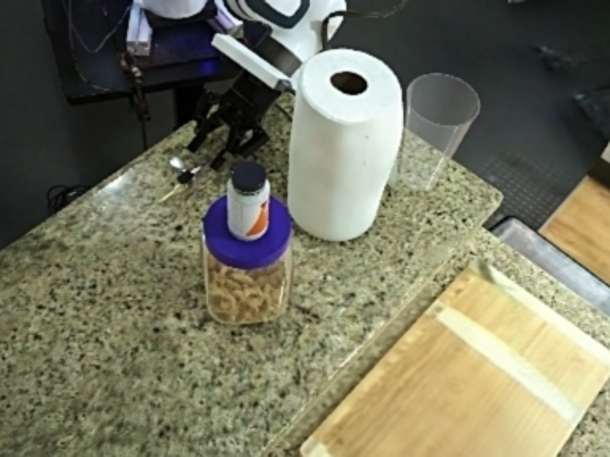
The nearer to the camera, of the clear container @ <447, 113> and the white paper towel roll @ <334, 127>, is the white paper towel roll.
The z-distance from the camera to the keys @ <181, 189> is 117.8 centimeters.
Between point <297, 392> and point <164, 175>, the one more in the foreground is point <297, 392>.
